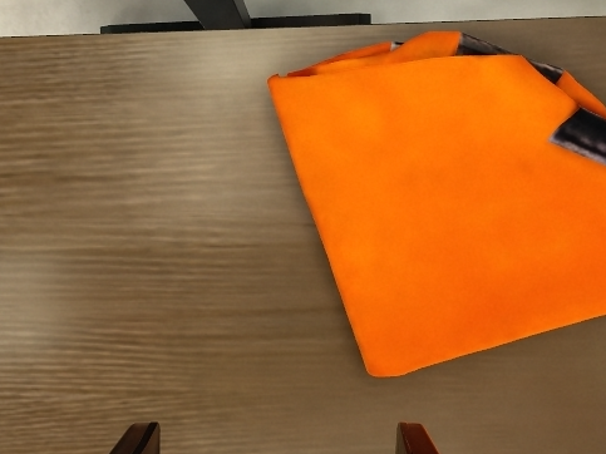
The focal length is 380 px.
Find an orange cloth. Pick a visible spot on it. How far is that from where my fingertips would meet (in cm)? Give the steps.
Where the fingertips would meet: at (278, 449), depth ≈ 10.2 cm
Orange cloth: at (471, 208), depth ≈ 17.5 cm
Ahead = object depth - fingertip depth = 17.5 - 10.2 = 7.3 cm
Right of the fingertips ≈ 8.5 cm
Down from the fingertips ≈ -6.0 cm
Straight-line distance = √(ahead² + right² + down²) = √(7.3² + 8.5² + (-6.0)²) = 12.7 cm
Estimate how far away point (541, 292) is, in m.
0.175
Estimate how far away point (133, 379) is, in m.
0.197
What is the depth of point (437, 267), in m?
0.176
